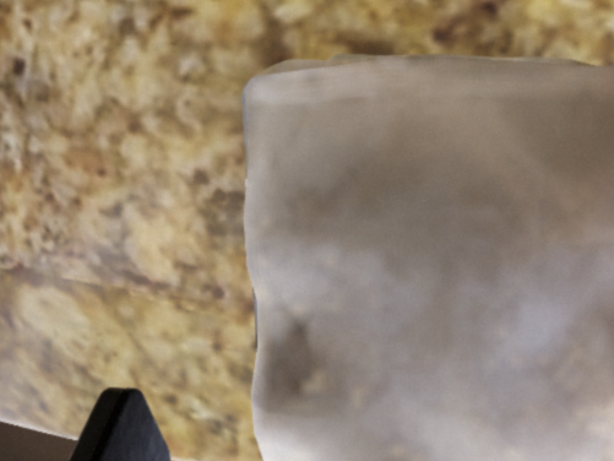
- What's the distance from my viewpoint to the point at (128, 167)? Use a full sentence.
- The camera is separated from the point at (128, 167) by 22.6 centimeters.
- Of the point at (544, 285) and the point at (59, 270), which one is farther from the camera? Use a full sentence.
- Between the point at (59, 270) and the point at (544, 285), the greater distance from the camera belongs to the point at (59, 270).
- Could you tell me how far apart the point at (544, 285) and the point at (407, 370) really are? Use a full sentence.
- distance from the point at (544, 285) to the point at (407, 370) is roughly 2.6 centimeters
- What's the depth of the point at (94, 334) in this frame? Use a full sentence.
- In camera coordinates, the point at (94, 334) has a depth of 25.4 centimeters.
- Straight-line distance, the point at (59, 270) to the point at (248, 27)? Use a full sentence.
- The direct distance between the point at (59, 270) and the point at (248, 27) works out to 13.3 centimeters.
- Please report the distance between the lens and the point at (110, 427). Use a full sentence.
- Seen from the camera, the point at (110, 427) lies at a depth of 8.4 centimeters.
